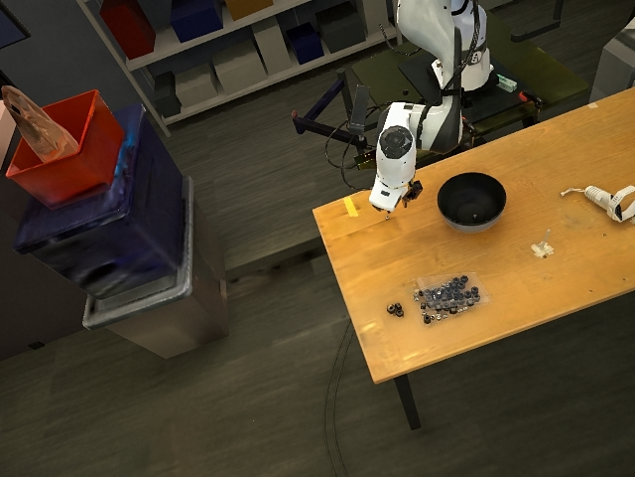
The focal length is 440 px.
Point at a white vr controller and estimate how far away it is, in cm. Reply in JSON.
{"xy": [610, 204], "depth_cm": 110.0}
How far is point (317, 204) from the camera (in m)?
2.47
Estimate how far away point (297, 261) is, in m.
2.26
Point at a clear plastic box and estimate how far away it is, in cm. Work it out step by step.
Location: (458, 293)
Endpoints: (408, 305), (480, 279)
Apparent span = √((480 − 408)² + (305 − 279)²) = 77 px
Physical span ≈ 18.9 cm
Distance from the camera = focal length × physical span ÷ apparent span = 440 × 18.9 ÷ 77 = 108.0 cm
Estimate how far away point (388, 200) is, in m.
1.03
